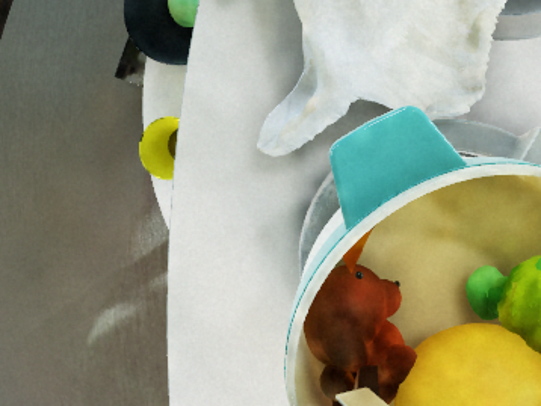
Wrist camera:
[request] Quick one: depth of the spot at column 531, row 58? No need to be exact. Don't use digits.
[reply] eighteen centimetres
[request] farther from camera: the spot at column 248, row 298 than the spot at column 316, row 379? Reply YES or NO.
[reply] YES
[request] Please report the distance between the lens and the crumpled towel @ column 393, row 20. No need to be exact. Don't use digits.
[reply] fifteen centimetres
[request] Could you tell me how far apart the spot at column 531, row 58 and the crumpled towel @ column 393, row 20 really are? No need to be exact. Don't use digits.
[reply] eight centimetres
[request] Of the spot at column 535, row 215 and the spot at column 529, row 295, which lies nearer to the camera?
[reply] the spot at column 529, row 295
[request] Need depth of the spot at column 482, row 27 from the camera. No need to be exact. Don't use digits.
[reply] sixteen centimetres
